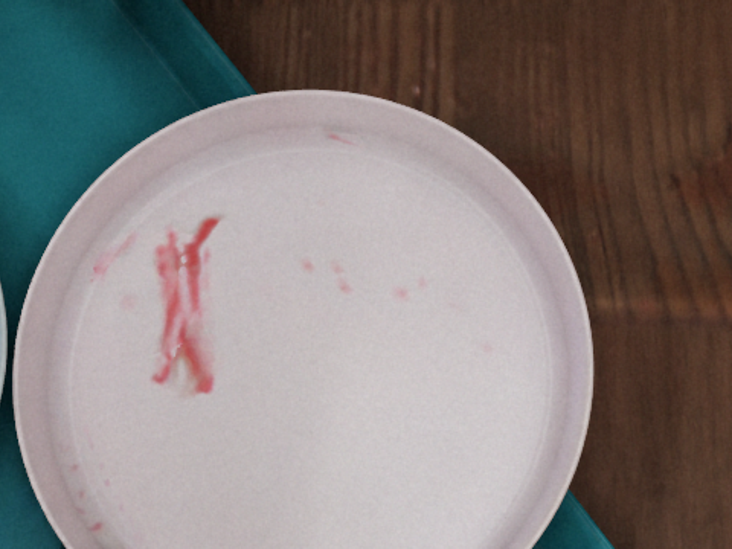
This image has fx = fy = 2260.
Estimate depth: the spot at pixel (363, 205). Measure in centimetres.

74.1

Estimate depth: the spot at pixel (177, 84). Measure in centimetres.

77.7

Estimate depth: the spot at pixel (77, 189). Measure in centimetres.

76.3

Estimate depth: the spot at pixel (96, 32). Measure in centimetres.

78.2

